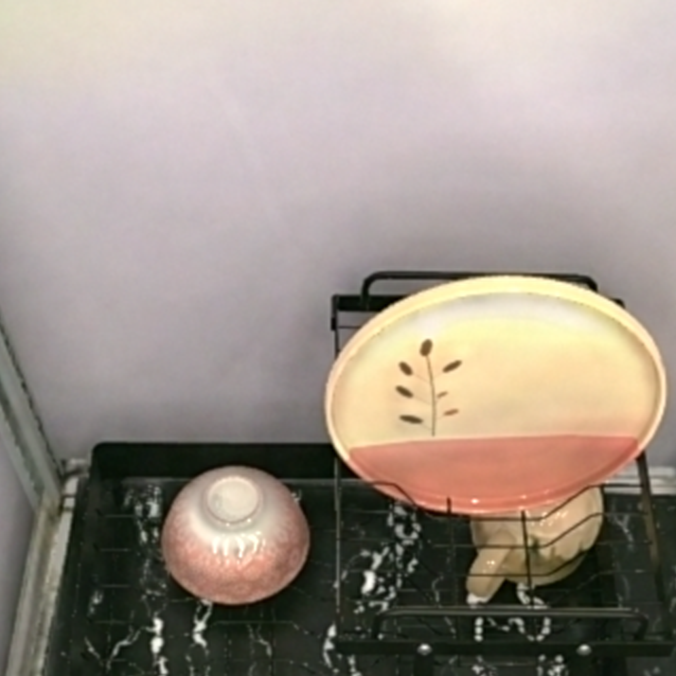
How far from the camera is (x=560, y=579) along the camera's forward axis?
1.183 metres

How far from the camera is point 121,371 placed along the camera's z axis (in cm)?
119.8

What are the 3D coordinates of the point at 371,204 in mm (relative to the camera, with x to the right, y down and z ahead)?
(23, -90, 1018)

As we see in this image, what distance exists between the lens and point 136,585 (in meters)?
1.196

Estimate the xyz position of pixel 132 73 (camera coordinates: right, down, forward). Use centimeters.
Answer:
(-12.5, -16.0, 92.6)

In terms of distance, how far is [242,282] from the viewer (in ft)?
3.594

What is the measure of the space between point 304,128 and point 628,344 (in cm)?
24.5

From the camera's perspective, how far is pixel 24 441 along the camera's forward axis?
1.226m

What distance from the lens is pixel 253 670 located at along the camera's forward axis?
1149mm

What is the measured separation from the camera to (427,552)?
3.944 feet

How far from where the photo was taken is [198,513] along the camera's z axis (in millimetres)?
1145

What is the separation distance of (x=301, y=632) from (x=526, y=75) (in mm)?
485

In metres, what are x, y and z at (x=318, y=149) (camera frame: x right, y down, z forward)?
(-0.012, -0.121, 0.975)

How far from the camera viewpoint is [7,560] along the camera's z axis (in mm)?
1242
